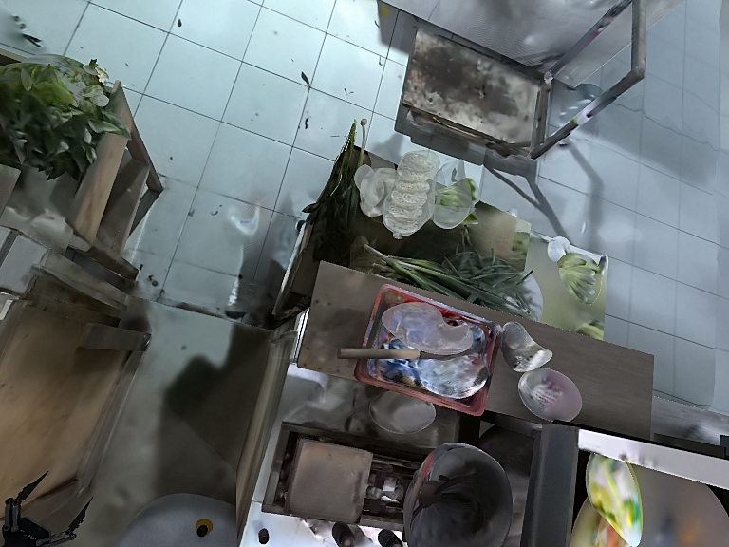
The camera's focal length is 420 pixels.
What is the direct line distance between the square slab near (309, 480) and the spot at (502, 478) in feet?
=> 1.6
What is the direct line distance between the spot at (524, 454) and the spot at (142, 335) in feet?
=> 5.1
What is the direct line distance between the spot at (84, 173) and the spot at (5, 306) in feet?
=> 1.5
